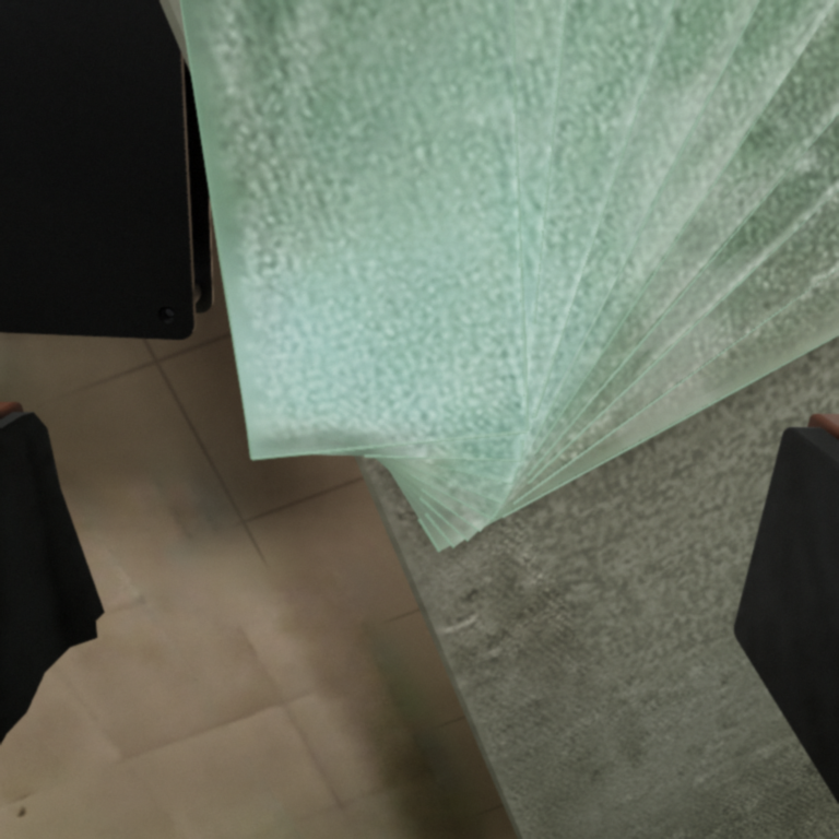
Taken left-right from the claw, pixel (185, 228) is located 17.6 cm left.
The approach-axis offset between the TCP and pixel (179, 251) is 41.0 cm.
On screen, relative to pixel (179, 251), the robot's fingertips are lower.
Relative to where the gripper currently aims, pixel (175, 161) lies 17.6 cm left and 3.0 cm up.
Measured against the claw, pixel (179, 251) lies left.
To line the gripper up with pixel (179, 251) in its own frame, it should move 18.2 cm left and 3.1 cm down.
